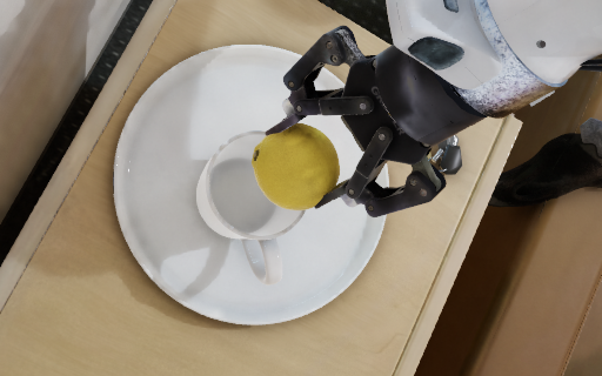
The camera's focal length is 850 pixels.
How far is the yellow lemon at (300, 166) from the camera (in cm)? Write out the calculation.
Physical size ≈ 6.5 cm
Edge pixels: (258, 184), (336, 152)
Size in the image = √((336 - 258)² + (184 - 152)²) = 84 px
Distance = focal length × physical size / size in the image = 850 × 6.5 / 84 = 65.8 cm
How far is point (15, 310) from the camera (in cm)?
74.9
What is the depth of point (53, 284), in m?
0.761
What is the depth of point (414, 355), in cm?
84.2
